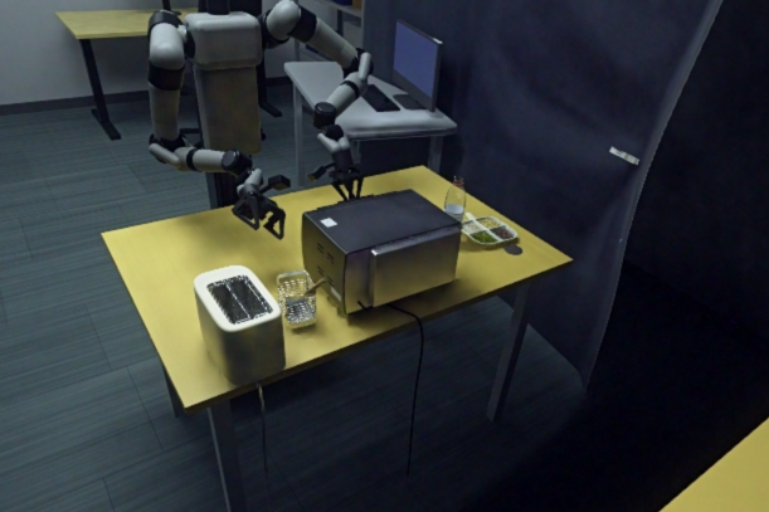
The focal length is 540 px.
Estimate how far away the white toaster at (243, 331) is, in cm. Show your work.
Real size ~ 26.7 cm
Edges: (227, 266), (256, 381)
Size in the image = sqrt((256 - 227)**2 + (381 - 266)**2) = 119 px
Depth = focal length * real size / size in the image = 540 * 26.7 / 119 = 121.2 cm
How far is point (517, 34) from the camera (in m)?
2.216
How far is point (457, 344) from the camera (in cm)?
246.5
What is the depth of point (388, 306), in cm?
142.0
